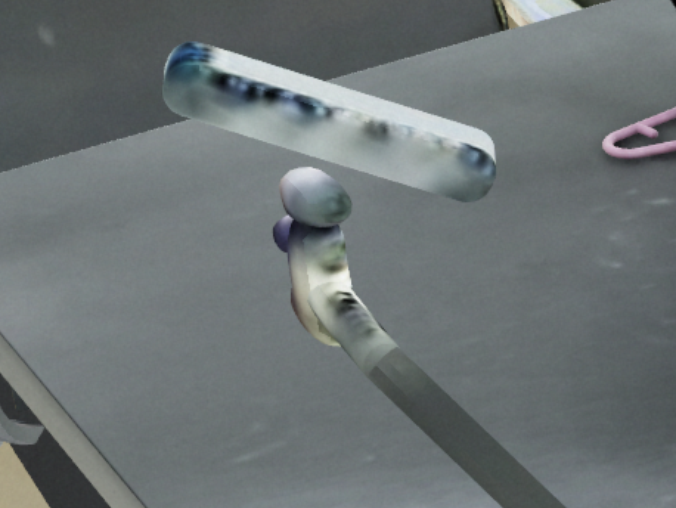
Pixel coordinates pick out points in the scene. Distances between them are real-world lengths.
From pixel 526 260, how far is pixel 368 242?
109mm

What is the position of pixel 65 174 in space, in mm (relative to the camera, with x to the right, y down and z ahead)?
(-186, -54, 2608)

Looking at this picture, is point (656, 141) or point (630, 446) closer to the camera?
point (630, 446)

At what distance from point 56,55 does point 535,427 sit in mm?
799

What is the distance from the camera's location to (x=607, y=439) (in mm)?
2233

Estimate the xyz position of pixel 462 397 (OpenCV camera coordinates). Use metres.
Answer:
(0.075, 0.086, 2.291)

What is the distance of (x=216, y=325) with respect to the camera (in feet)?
7.87

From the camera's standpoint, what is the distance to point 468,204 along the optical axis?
2513 millimetres

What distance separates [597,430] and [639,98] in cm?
44.3

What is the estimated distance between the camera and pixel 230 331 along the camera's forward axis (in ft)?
7.84

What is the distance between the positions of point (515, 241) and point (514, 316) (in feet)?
0.33

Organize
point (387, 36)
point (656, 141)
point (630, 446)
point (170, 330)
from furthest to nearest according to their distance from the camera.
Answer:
1. point (387, 36)
2. point (656, 141)
3. point (170, 330)
4. point (630, 446)

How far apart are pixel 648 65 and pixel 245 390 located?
493mm

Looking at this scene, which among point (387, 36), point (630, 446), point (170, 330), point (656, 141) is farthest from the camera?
point (387, 36)

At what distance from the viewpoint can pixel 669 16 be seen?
2741mm

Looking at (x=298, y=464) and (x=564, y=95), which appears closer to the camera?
(x=298, y=464)

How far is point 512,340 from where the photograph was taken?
92.40 inches

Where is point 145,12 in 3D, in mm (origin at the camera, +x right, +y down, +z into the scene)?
(-149, -186, 2953)

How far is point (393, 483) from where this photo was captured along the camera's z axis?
7.257 ft

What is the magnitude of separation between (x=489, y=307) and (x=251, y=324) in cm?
14.9

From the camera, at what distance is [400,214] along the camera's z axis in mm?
2509

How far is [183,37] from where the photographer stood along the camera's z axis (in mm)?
2958
